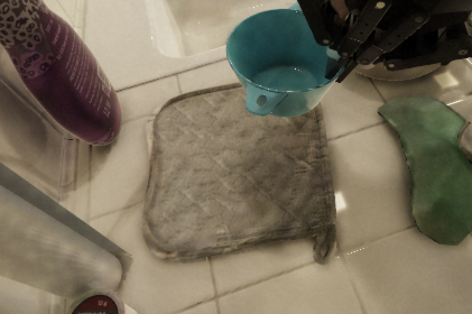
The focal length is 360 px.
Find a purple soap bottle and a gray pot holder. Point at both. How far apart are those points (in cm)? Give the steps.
Purple soap bottle: at (71, 98), depth ≈ 34.4 cm
Gray pot holder: at (225, 200), depth ≈ 34.9 cm
Difference in the image plane ≈ 17.6 cm
Depth difference = 34.9 - 34.4 = 0.5 cm
Straight-line distance = √(difference in the image plane² + depth difference²) = √(17.6² + 0.5²) = 17.6 cm
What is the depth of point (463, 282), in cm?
28.9
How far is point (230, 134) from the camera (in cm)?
39.4
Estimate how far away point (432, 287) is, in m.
0.29
